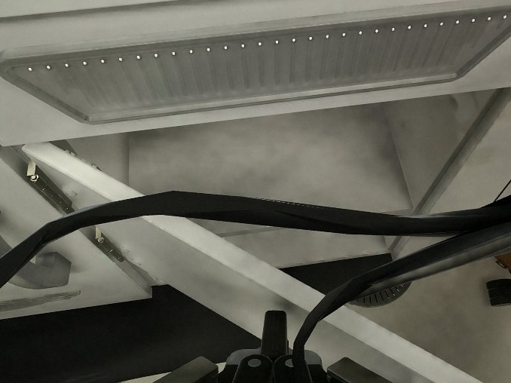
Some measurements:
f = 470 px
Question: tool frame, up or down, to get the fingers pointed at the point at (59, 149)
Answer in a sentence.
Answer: In the tool frame, pointing straight at the point at (59, 149) requires the gripper to move up.

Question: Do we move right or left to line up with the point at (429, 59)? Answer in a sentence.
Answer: The point at (429, 59) lies to the gripper's right.

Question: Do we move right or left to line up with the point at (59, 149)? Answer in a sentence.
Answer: The point at (59, 149) lies to the gripper's left.

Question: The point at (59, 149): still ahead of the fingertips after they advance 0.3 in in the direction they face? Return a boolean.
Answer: true

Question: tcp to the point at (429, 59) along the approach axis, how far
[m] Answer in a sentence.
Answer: For the fingertips to be even with the point at (429, 59), the arm must advance 0.007 m.

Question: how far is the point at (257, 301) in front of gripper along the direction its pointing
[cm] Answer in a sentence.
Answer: Measured along the approach axis, the fingertips are short of the point at (257, 301) by 1.7 cm.

